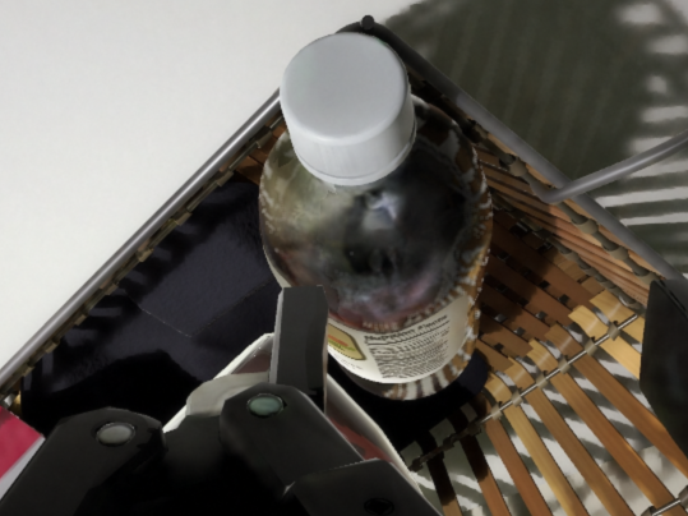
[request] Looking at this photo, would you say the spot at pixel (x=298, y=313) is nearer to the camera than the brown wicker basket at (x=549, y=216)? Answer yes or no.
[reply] Yes
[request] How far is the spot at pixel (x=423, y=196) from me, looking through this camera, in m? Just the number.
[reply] 0.249
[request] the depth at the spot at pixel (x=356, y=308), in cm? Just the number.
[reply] 26.7
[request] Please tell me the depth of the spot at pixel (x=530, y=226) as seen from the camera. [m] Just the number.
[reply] 0.379
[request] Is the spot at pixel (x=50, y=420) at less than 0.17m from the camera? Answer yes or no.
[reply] No
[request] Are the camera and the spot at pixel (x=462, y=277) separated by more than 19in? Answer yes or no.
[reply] No
